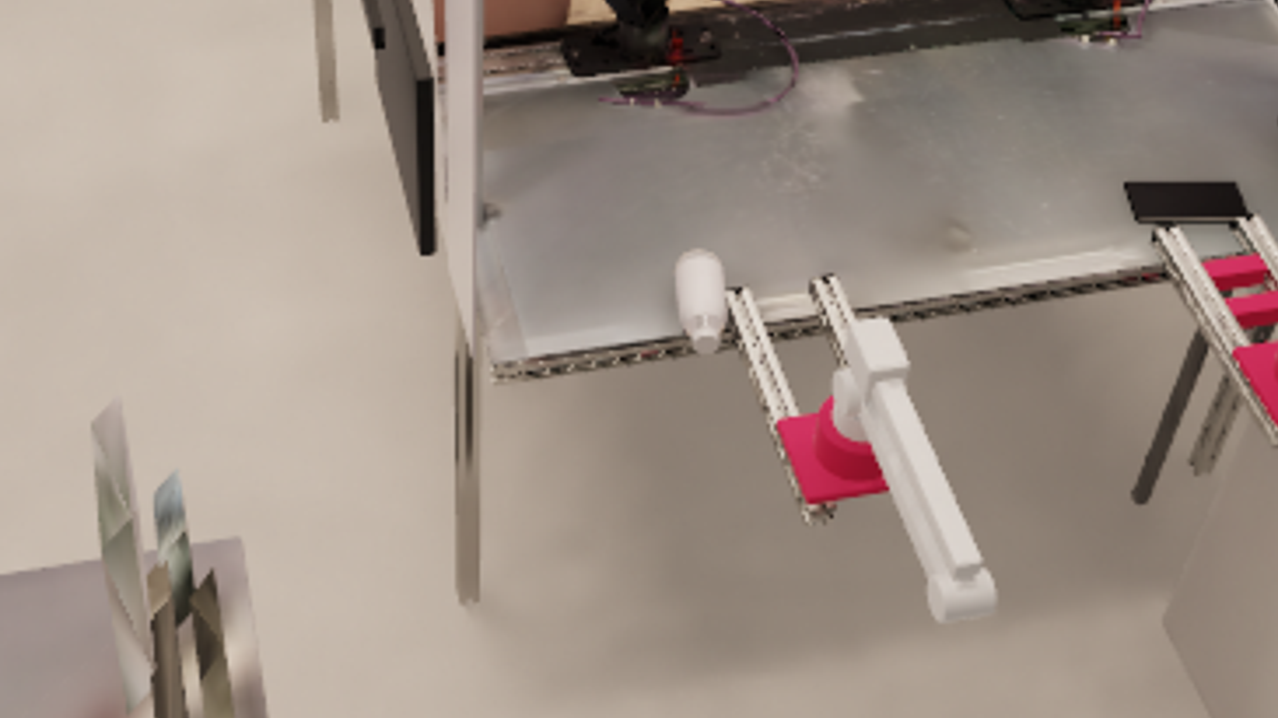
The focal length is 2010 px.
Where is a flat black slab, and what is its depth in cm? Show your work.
Location: (1223, 211)
Endpoints: (1131, 203), (1245, 203)
Apparent size = 1245 - 1131 = 114 px
Actual size ≈ 13.9 cm
Depth = focal length * actual size / apparent size = 2010 * 13.9 / 114 = 245.1 cm
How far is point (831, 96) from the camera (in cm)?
253.9
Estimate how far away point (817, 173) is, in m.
2.438
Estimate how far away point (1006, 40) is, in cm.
263.0
